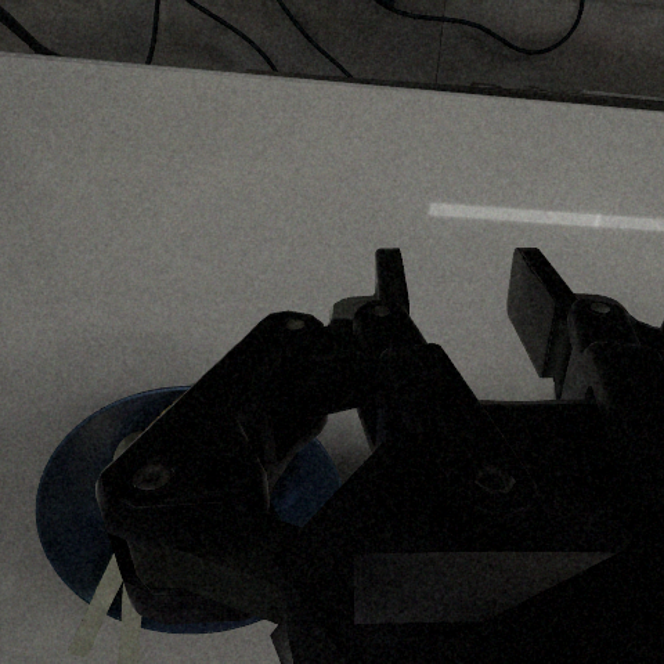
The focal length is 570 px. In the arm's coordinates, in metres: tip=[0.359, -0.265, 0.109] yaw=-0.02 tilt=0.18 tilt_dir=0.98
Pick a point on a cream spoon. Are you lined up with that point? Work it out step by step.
Cream spoon: at (79, 648)
Spot straight below the gripper: (368, 196)
Error right in the image ≈ -0.185 m
Error up in the image ≈ -0.246 m
Image right, in the arm's axes = (cos(yaw), sin(yaw)) = (cos(-0.02), sin(-0.02)) = (1.000, -0.020)
Image up, in the arm's axes = (-sin(yaw), cos(yaw)) = (0.020, 1.000)
Move = error right * image right + error up * image up = -0.185 * (1.000, -0.020) + (-0.246) * (0.020, 1.000) = (-0.190, -0.242) m
Target = tip + move = (0.359, -0.265) + (-0.190, -0.242) = (0.169, -0.507) m
Distance to move = sqrt((-0.190)^2 + (-0.242)^2) = 0.308 m
Lined up (within 0.02 m)? 0.308 >= 0.02, so no
